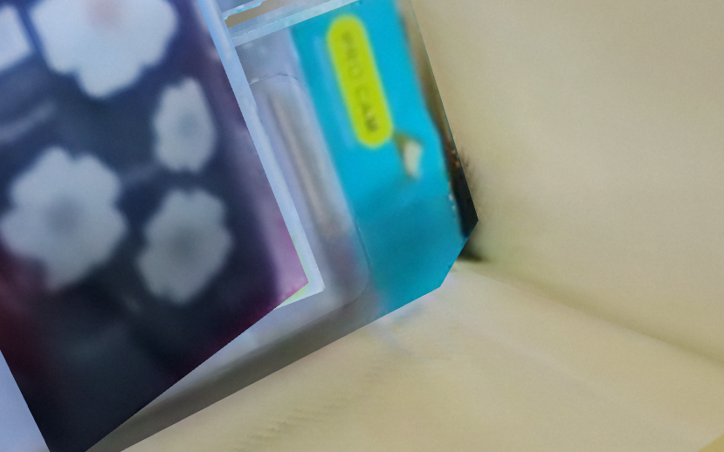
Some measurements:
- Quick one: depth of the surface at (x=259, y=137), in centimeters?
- 23.4 centimeters.
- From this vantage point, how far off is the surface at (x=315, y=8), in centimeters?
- About 26.9 centimeters from the camera.
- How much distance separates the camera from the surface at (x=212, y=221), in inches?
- 8.6 inches from the camera.
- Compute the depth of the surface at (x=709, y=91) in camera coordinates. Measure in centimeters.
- Somewhere near 18.3 centimeters.
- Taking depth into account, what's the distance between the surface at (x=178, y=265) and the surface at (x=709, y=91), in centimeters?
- About 12.8 centimeters apart.
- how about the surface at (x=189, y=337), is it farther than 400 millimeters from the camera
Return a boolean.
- False
